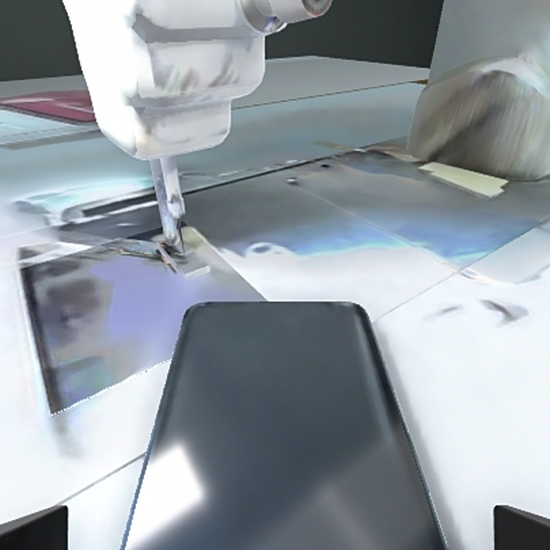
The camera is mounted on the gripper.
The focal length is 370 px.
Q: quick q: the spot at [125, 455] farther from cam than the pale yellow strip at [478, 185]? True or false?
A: False
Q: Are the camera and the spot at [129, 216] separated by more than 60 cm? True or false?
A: False
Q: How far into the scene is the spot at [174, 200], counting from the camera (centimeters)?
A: Around 17.3 cm
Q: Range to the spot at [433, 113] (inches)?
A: Around 11.9 in
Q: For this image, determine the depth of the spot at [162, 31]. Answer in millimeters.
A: Around 103 mm
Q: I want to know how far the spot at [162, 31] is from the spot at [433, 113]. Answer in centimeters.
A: Around 26.6 cm
